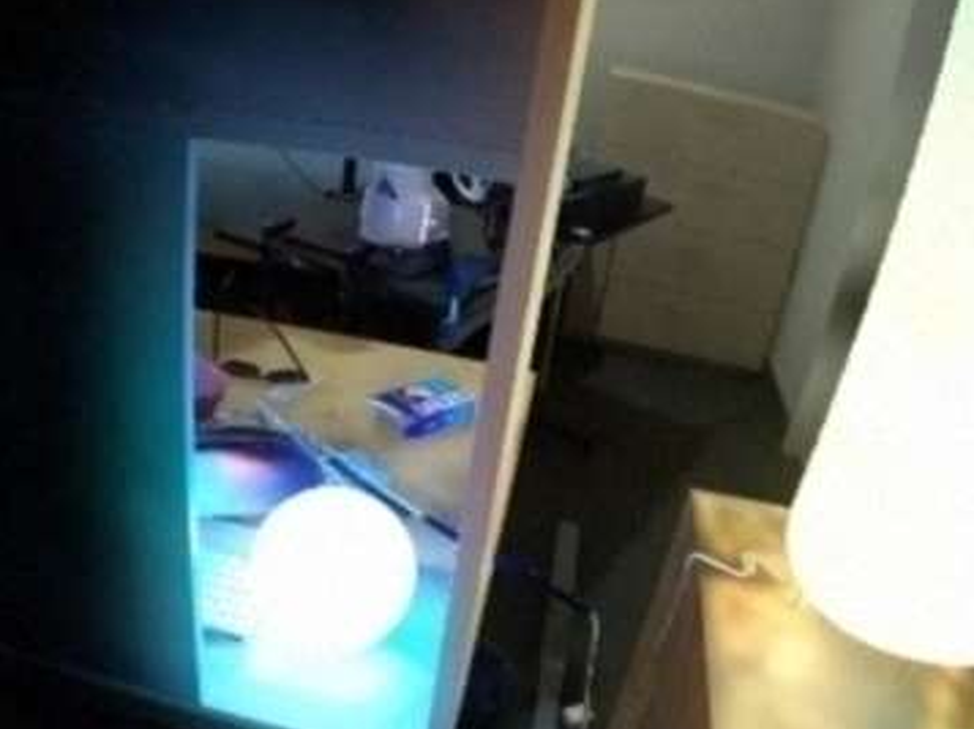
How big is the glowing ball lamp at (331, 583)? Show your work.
True size ≈ 14.1 cm
Opposite edges: (331, 486), (331, 655)
Size in pixels = 655 − 486 = 169 px
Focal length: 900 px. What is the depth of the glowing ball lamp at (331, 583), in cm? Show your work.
Depth = focal length × true size / size in pixels = 900 × 14.1 / 169 = 75.1 cm
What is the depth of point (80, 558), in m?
0.640
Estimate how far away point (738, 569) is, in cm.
108.6
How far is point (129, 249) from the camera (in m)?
0.508
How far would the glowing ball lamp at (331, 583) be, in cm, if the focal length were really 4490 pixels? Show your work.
Depth = focal length × true size / size in pixels = 4490 × 14.1 / 169 = 374.6 cm
